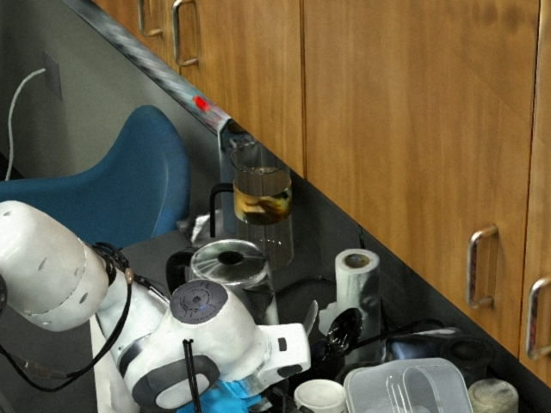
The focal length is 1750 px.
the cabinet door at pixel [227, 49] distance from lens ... 238cm.
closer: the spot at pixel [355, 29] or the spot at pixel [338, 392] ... The spot at pixel [355, 29].
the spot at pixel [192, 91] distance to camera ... 362cm.
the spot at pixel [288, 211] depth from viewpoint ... 296cm.
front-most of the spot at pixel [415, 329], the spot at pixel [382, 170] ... The spot at pixel [382, 170].
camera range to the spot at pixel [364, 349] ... 272cm.
